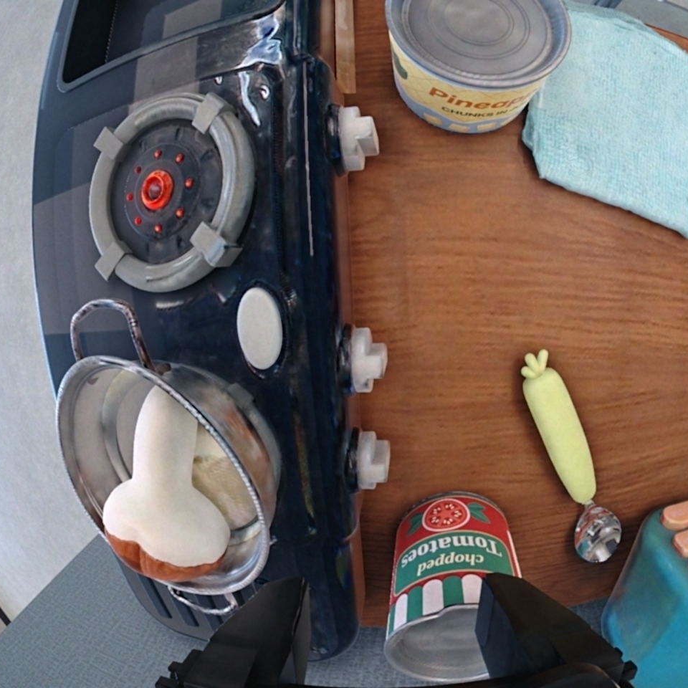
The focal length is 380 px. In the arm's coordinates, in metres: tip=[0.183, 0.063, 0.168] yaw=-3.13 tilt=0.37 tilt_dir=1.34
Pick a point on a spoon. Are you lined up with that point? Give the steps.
Spoon: pixel (553, 400)
Spot straight below the gripper: (404, 447)
Offset right in the image ≈ 0.070 m
Offset up in the image ≈ 0.033 m
Image right, in the arm's axes = (cos(yaw), sin(yaw)) = (cos(-3.13), sin(-3.13)) = (-1.000, -0.012)
Image up, in the arm's axes = (-sin(yaw), cos(yaw)) = (0.012, -1.000)
Move = offset right × image right + offset up × image up = 0.070 × (-1.000, -0.012) + 0.033 × (0.012, -1.000) = (-0.070, -0.034) m
Goal = tip + move = (0.183, 0.063) + (-0.070, -0.034) = (0.113, 0.029) m
Distance to move = √((-0.070)² + (-0.034)²) = 0.078 m
Lined up (within 0.02 m)? 0.078 ≥ 0.02, so no
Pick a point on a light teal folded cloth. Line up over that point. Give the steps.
Light teal folded cloth: pixel (610, 76)
Spot straight below the gripper: (404, 447)
Offset right in the image ≈ 0.102 m
Offset up in the image ≈ 0.196 m
Image right, in the arm's axes = (cos(yaw), sin(yaw)) = (cos(-3.13), sin(-3.13)) = (-1.000, -0.012)
Image up, in the arm's axes = (-sin(yaw), cos(yaw)) = (0.012, -1.000)
Move = offset right × image right + offset up × image up = 0.102 × (-1.000, -0.012) + 0.196 × (0.012, -1.000) = (-0.100, -0.197) m
Goal = tip + move = (0.183, 0.063) + (-0.100, -0.197) = (0.083, -0.134) m
Distance to move = √((-0.100)² + (-0.197)²) = 0.221 m
Lined up before moving (within 0.02 m)? 0.221 ≥ 0.02, so no
